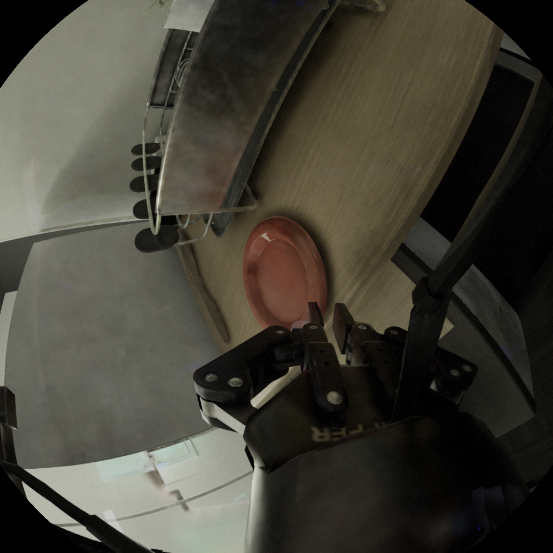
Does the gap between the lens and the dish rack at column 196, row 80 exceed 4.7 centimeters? yes
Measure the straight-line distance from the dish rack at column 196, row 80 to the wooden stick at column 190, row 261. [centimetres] 42.8
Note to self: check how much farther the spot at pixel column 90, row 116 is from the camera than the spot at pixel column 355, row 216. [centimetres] 24.1
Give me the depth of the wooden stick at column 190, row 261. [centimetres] 49.4
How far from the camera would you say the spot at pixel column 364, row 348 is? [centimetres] 9.7
